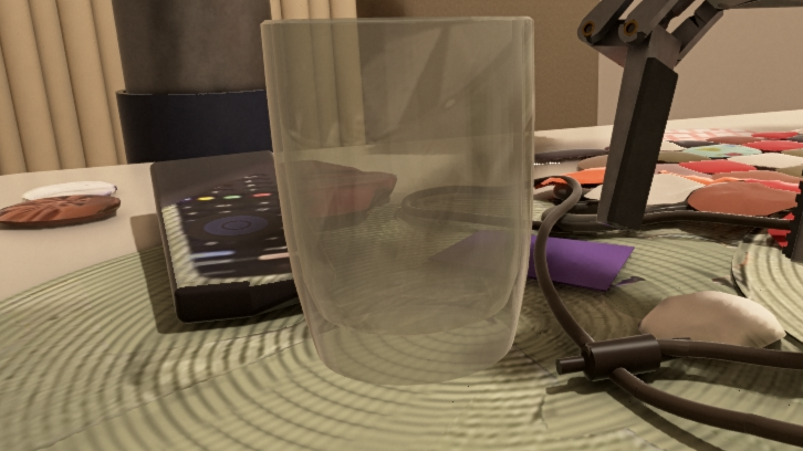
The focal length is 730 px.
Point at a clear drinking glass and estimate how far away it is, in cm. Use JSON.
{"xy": [449, 108], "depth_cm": 19.8}
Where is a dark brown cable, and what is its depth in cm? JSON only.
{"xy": [607, 356], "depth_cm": 22.4}
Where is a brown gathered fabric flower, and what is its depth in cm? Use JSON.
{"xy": [43, 210], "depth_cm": 43.1}
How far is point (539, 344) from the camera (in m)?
0.260
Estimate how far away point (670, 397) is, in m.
0.204
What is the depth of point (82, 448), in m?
0.200
